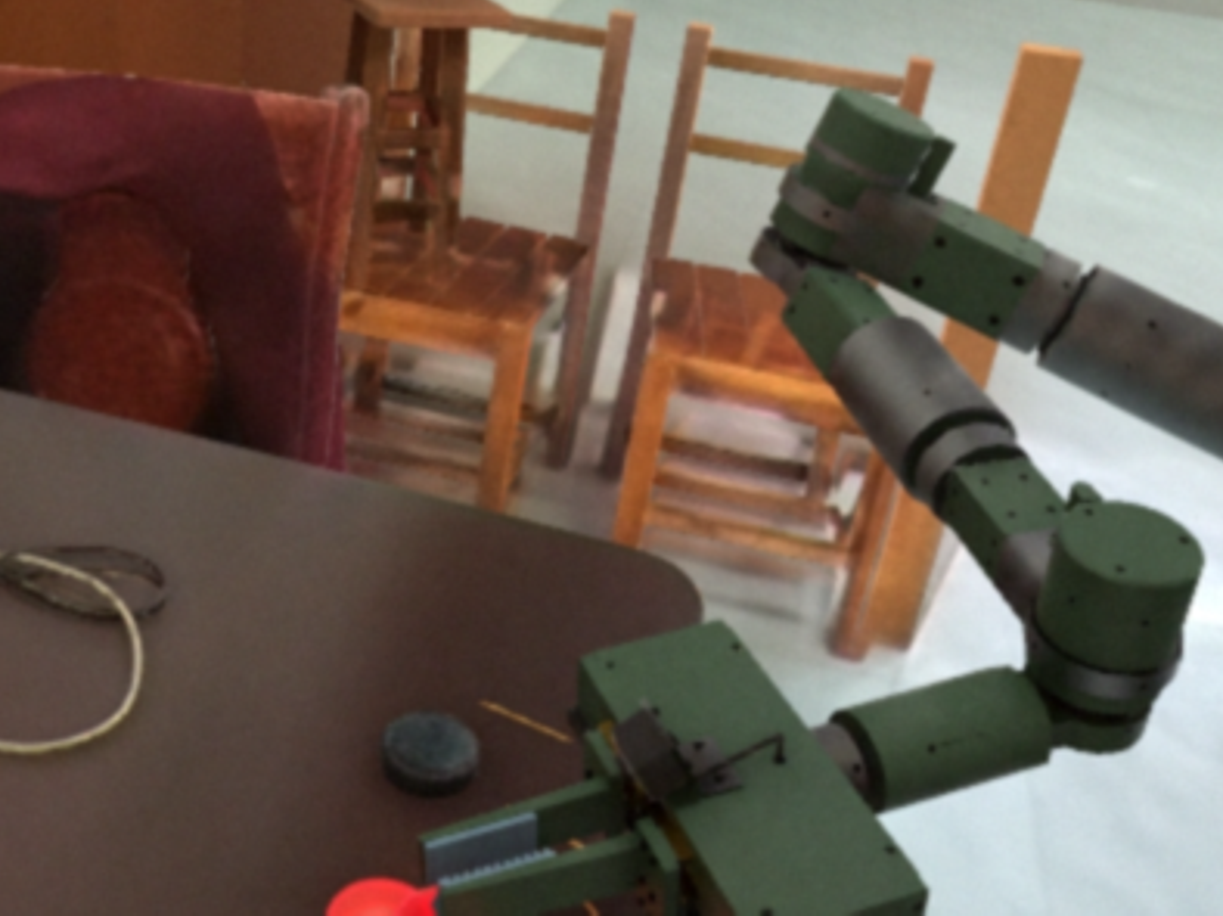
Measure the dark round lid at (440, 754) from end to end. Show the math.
True span ≈ 5.1 cm
Endpoints: (378, 754), (477, 754)
Apparent span = 477 - 378 = 99 px
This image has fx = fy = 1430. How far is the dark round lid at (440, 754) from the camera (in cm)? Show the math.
Distance = focal length · true span / apparent span = 1430 · 5.1 / 99 = 73.7 cm
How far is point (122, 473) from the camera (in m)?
0.974
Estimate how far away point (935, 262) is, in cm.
81.2
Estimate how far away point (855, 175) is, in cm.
81.5
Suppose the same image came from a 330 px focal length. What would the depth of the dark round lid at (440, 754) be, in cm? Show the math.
Distance = focal length · true span / apparent span = 330 · 5.1 / 99 = 17.0 cm
